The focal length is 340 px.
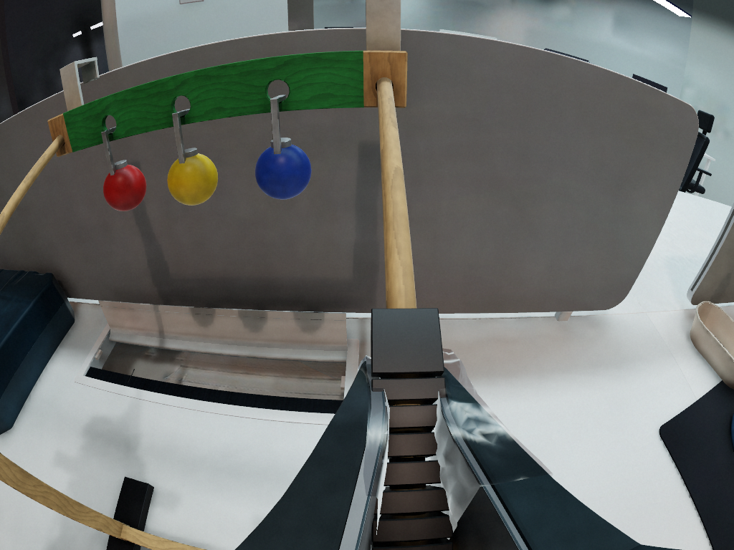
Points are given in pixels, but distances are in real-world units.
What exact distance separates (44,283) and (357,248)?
0.493 metres

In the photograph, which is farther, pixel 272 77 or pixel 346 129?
pixel 346 129

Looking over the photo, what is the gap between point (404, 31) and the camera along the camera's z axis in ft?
0.726

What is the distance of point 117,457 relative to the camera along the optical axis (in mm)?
264

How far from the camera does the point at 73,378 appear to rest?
0.332 metres

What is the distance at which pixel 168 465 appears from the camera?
0.884 ft

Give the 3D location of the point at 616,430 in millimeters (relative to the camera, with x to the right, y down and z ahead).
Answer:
(298, 186, 293)

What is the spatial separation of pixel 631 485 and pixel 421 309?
0.391 metres

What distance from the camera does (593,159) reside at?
11.07 inches

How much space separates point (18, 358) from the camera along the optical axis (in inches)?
11.04

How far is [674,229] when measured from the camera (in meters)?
0.701

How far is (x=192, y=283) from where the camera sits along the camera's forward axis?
400 millimetres

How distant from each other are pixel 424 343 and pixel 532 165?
0.963ft

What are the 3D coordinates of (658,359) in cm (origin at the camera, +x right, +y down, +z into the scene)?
(44.5, 12.9, 36.7)

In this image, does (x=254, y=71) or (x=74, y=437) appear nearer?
(x=254, y=71)

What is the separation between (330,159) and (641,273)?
65.1 centimetres

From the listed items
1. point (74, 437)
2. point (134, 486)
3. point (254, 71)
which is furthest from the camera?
point (74, 437)

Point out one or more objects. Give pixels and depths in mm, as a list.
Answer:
- yellow bauble (196,184): 178 mm
- trestle (129,529): 189 mm
- red bauble (130,182): 182 mm
- compartment lid (295,339): 401 mm
- green crossbar (247,84): 157 mm
- blue bauble (275,165): 172 mm
